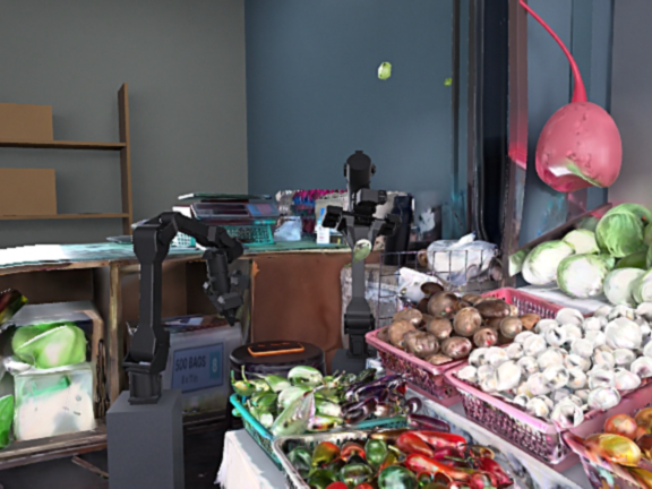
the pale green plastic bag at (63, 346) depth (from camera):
1.76 m
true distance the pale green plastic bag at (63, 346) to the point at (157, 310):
0.67 m
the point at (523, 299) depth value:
1.48 m
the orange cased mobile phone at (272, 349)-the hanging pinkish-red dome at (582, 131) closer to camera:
the hanging pinkish-red dome
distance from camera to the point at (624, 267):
1.35 m
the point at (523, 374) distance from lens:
1.01 m
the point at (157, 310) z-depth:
1.28 m
